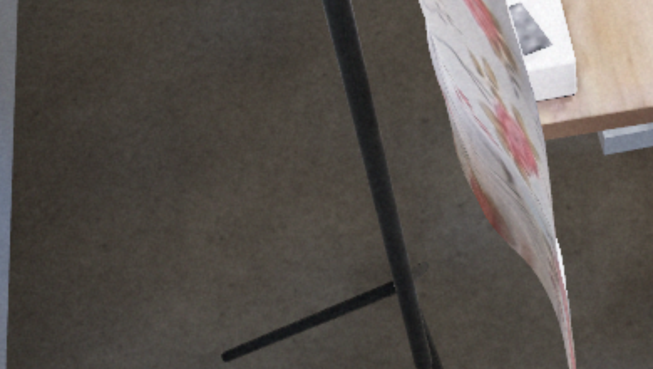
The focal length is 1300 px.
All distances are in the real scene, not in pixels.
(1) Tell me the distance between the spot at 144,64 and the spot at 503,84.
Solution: About 145cm.
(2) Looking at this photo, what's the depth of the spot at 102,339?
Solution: That's 193cm.
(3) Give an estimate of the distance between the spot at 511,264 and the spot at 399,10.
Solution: Looks like 51cm.
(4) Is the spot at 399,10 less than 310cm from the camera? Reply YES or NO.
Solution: YES
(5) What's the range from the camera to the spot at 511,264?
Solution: Maybe 189cm.
